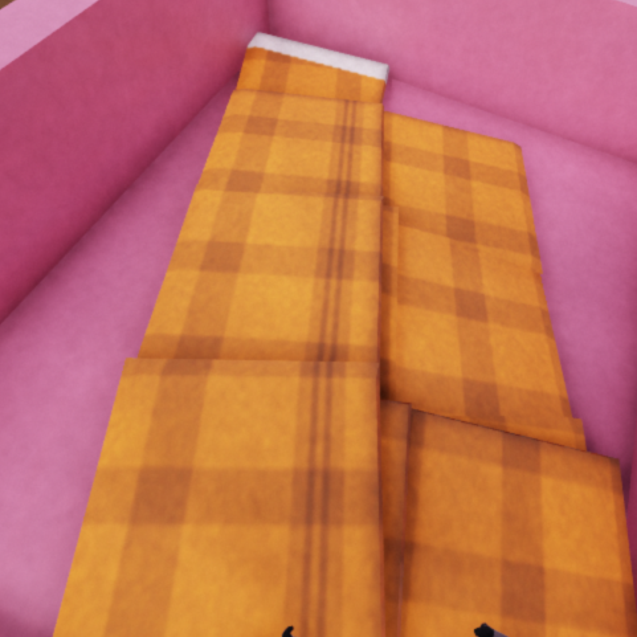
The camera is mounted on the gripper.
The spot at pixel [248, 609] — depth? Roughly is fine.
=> 0.09 m
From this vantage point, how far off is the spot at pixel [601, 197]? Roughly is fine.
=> 0.20 m
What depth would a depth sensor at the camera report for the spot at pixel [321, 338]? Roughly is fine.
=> 0.13 m
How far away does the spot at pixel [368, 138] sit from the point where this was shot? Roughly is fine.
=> 0.19 m
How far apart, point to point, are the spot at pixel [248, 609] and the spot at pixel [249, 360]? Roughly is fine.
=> 0.06 m
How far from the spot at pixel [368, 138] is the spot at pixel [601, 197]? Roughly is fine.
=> 0.13 m
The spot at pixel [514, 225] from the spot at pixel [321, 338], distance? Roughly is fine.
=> 0.11 m
